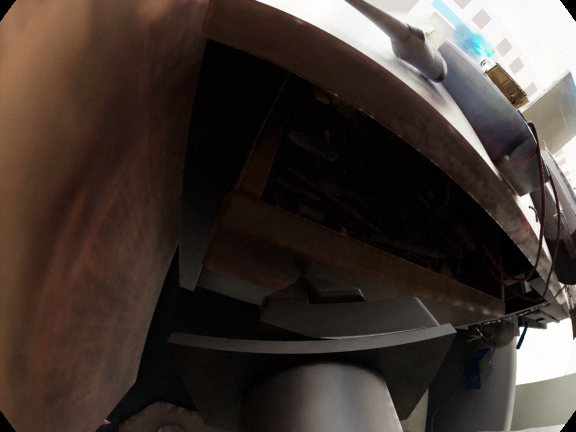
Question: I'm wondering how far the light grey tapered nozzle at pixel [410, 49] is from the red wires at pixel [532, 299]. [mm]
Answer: 338 mm

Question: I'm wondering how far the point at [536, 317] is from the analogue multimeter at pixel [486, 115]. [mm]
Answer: 1402 mm

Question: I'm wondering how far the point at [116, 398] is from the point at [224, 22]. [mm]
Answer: 564 mm

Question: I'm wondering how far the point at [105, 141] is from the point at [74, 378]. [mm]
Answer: 224 mm

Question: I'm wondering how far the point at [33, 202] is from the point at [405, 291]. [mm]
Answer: 254 mm

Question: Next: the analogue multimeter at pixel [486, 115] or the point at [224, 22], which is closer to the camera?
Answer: the point at [224, 22]

